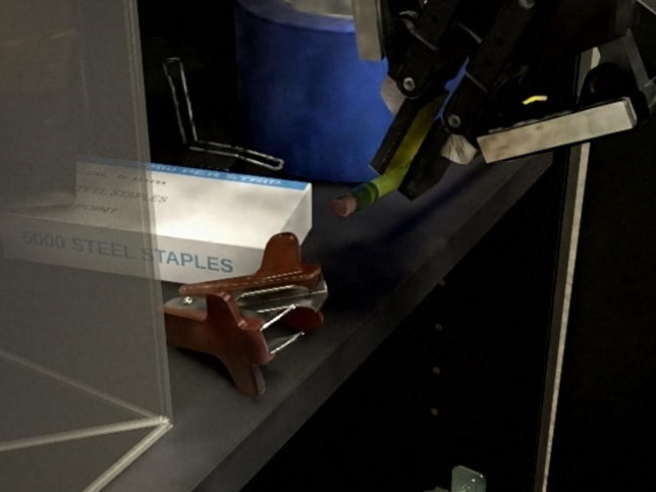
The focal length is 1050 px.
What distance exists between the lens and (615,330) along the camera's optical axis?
1.865 feet

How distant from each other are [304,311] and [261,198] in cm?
6.6

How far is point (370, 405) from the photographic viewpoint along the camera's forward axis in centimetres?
69.2

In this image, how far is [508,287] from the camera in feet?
1.938

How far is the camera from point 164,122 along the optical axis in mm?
536

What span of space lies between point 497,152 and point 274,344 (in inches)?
3.84

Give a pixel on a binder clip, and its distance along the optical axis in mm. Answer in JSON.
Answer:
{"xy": [212, 157], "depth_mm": 469}

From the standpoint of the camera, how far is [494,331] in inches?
24.03

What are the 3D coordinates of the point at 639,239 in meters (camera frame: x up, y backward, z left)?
(0.003, -0.534, -0.161)

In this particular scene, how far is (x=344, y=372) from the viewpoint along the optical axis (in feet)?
1.261

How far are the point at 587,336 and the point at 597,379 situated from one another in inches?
1.05

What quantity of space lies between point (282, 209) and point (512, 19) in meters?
0.129

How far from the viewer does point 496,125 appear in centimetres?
35.4

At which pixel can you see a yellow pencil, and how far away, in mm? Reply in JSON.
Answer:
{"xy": [338, 207], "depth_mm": 369}

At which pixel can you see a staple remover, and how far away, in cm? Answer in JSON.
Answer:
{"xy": [203, 316], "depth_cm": 35.4}

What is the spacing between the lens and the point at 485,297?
23.73 inches

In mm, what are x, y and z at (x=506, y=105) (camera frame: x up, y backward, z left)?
(49, -363, -63)
